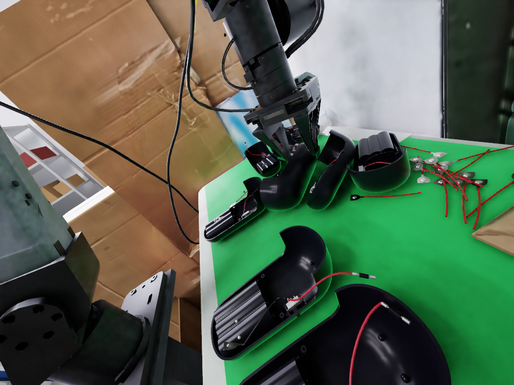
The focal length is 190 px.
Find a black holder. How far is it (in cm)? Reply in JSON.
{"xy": [267, 163], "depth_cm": 40.5}
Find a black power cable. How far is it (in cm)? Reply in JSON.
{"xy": [142, 168], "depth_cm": 33.7}
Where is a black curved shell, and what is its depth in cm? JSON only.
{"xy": [288, 183], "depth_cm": 26.0}
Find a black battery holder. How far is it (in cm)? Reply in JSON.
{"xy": [235, 331], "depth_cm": 16.1}
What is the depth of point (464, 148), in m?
0.223
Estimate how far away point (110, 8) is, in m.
0.383
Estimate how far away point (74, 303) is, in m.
0.150
